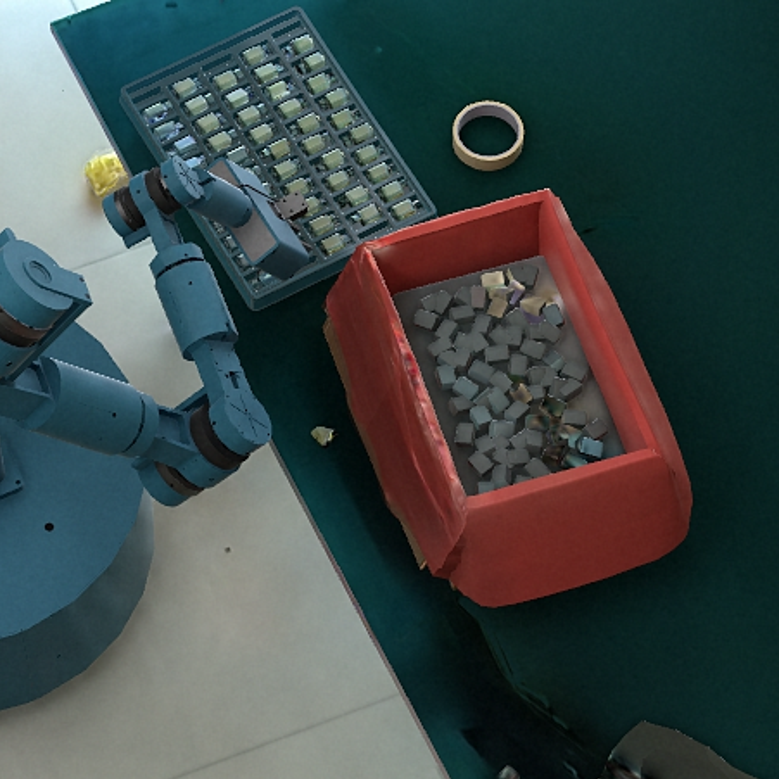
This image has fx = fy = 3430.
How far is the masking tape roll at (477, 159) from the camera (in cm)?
426.3
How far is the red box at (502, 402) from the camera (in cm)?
398.9
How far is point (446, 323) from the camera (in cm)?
400.2
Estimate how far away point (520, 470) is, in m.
3.925
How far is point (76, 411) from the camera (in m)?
3.690
